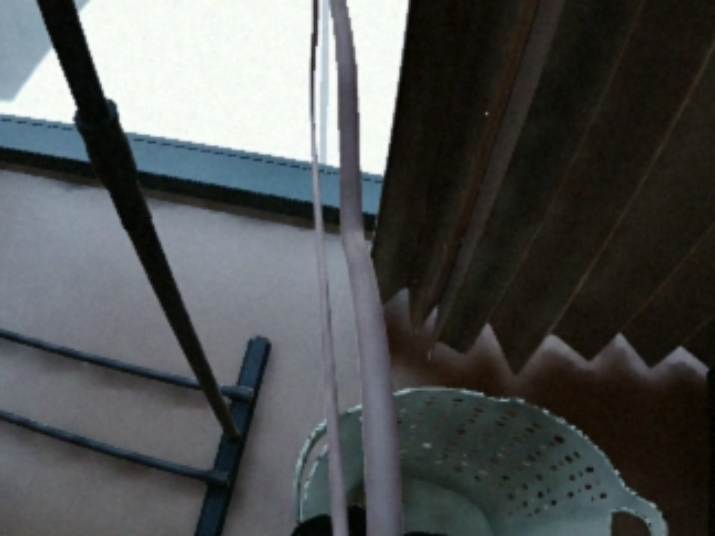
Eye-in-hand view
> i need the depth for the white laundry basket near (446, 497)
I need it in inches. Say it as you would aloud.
Thirty-seven inches.
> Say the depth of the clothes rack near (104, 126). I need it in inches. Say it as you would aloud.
Twelve inches.
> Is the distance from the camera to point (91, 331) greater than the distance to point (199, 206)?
No.
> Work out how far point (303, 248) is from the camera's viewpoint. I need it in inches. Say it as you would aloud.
Forty-six inches.
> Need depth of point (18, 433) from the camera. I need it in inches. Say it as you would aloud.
Thirty-six inches.
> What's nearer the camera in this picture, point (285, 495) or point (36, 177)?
Point (285, 495).
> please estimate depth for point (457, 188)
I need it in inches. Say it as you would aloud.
Twenty-eight inches.
